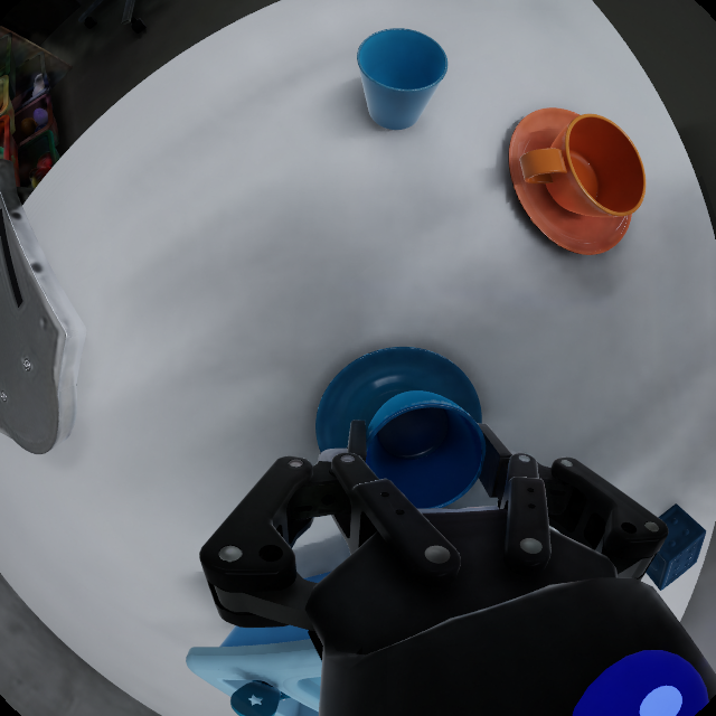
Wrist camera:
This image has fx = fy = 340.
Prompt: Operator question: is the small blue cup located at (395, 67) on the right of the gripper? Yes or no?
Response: no

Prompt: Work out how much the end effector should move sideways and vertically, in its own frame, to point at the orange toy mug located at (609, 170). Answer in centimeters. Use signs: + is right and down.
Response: (12.3, -15.6)

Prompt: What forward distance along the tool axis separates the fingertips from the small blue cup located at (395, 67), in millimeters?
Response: 11

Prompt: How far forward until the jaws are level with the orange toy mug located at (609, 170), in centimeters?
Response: 1.1

